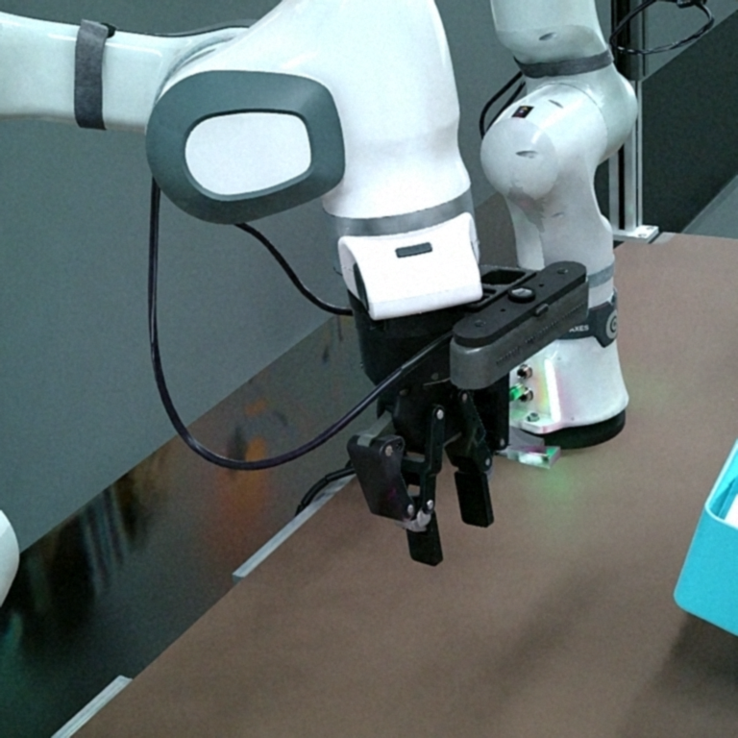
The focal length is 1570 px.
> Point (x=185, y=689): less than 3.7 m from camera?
yes
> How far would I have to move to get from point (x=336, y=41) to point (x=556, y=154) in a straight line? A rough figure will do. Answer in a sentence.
The straight-line distance between point (x=336, y=41) and point (x=556, y=154) is 0.8 m.
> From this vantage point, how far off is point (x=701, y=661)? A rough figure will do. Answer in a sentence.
The camera's distance to point (x=701, y=661) comes out to 1.5 m.
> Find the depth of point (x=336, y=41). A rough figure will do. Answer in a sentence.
The camera's distance to point (x=336, y=41) comes out to 0.9 m.
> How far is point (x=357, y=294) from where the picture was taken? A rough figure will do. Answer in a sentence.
Measured from the camera, point (x=357, y=294) is 0.9 m away.
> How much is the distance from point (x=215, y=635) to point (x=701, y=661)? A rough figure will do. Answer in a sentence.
The vector from point (x=215, y=635) to point (x=701, y=661) has a length of 0.5 m.
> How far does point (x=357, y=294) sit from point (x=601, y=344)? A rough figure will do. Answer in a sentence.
The real-world distance between point (x=601, y=344) and point (x=357, y=294) is approximately 1.0 m.
